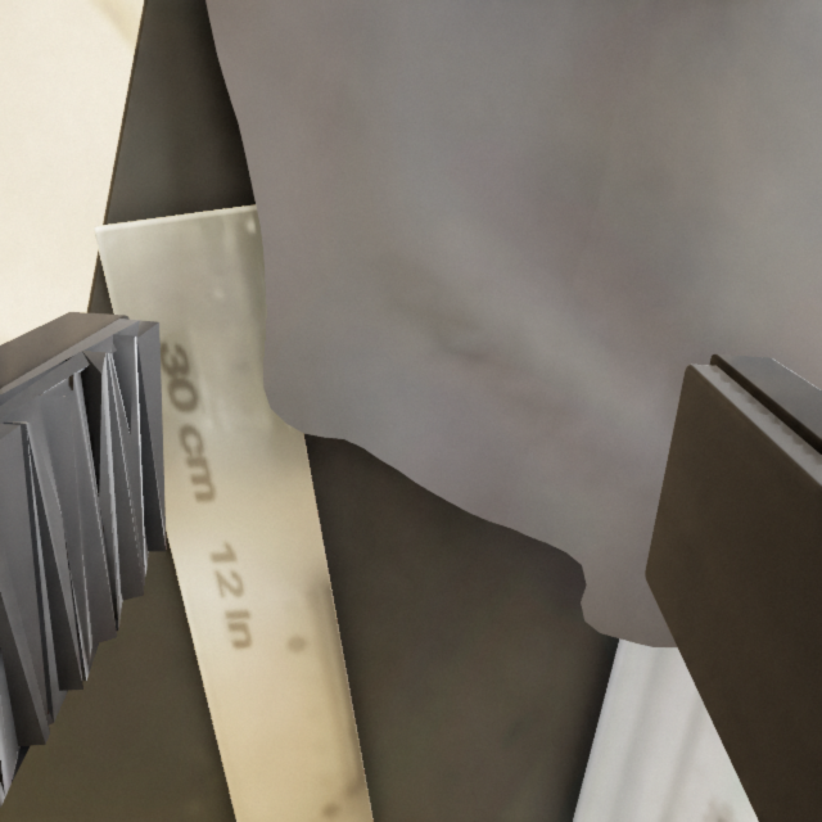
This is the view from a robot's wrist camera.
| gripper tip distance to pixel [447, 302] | 6 cm |
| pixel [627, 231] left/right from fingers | 4 cm to the right |
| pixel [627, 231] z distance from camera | 13 cm |
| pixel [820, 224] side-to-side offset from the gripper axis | 7 cm to the right |
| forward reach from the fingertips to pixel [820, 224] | 6 cm |
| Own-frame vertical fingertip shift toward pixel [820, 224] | up |
